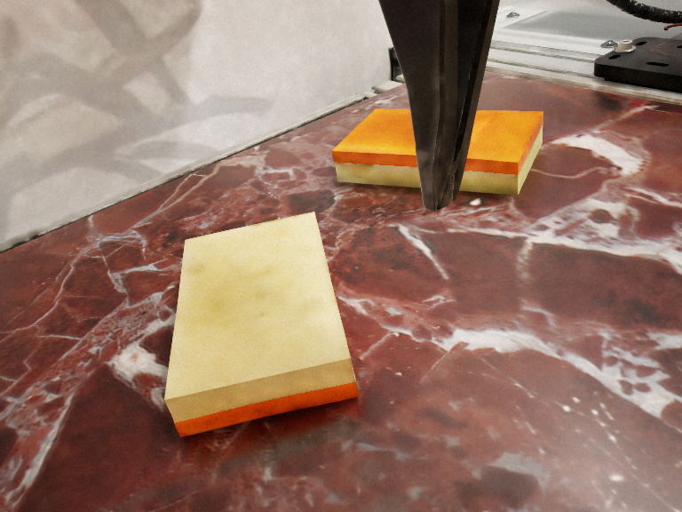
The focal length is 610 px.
Prompt: Quick one: depth of the yellow cleaning sponge @ [271, 313] (cm)?
Response: 25.2

Prompt: What depth would a depth sensor at the camera report for the surface at [345, 212] (cm)?
Response: 35.6

Prompt: What depth would a depth sensor at the camera report for the surface at [212, 179] (cm)?
Response: 42.6

Prompt: distance camera the surface at [329, 229]
(in cm)
Response: 34.2

Prompt: Which one is less deep in the scene, the surface at [591, 445] or the surface at [250, 312]?
Response: surface at [591, 445]

Prompt: What's the z-distance of the surface at [146, 210] from the camera (cm)?
Response: 40.2

